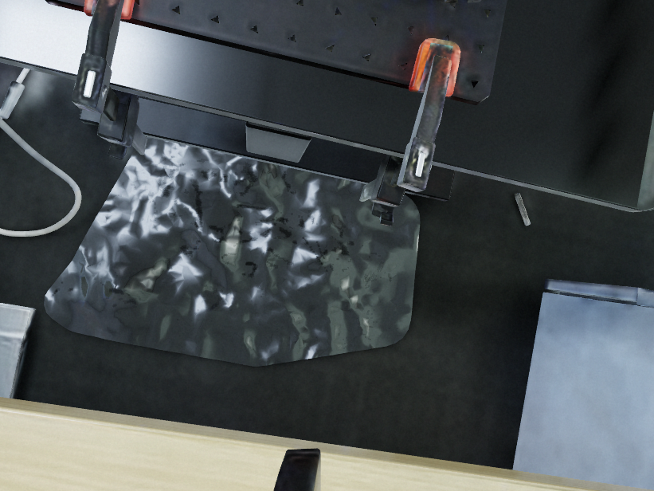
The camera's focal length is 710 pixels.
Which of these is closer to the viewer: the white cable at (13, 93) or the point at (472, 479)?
point at (472, 479)

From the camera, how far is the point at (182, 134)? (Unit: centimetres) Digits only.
114.3

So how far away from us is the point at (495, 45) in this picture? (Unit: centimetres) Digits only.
47.9

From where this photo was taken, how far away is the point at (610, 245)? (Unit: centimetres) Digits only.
127.2

